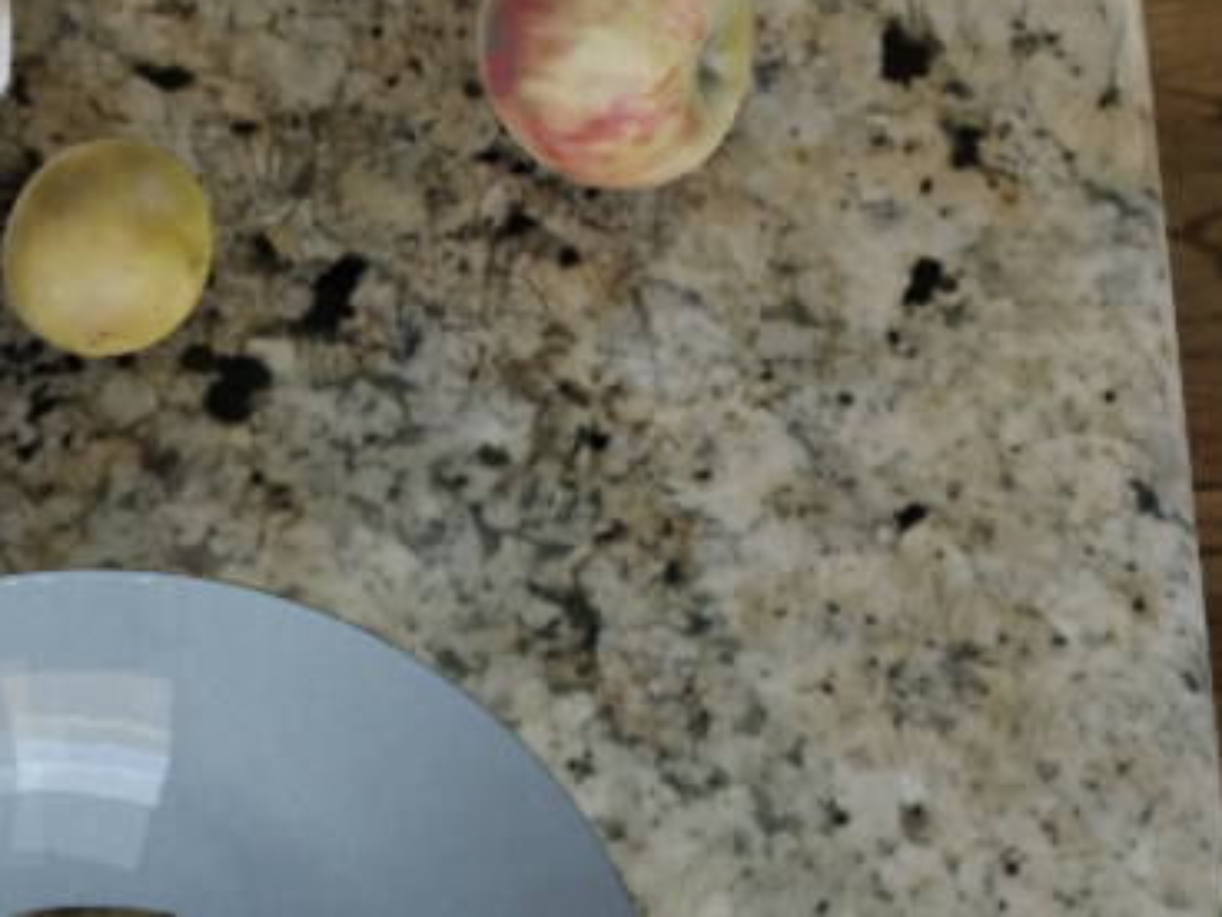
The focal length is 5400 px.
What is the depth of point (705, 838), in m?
1.466
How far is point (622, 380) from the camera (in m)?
1.543
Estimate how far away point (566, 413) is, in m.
1.535
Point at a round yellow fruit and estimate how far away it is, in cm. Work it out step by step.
Position in the image: (117, 247)
Opposite edges: (107, 139), (107, 355)
Apparent span = 355 - 139 = 216 px
Actual span ~ 6.1 cm
Depth = focal length * actual span / apparent span = 5400 * 6.1 / 216 = 152.5 cm
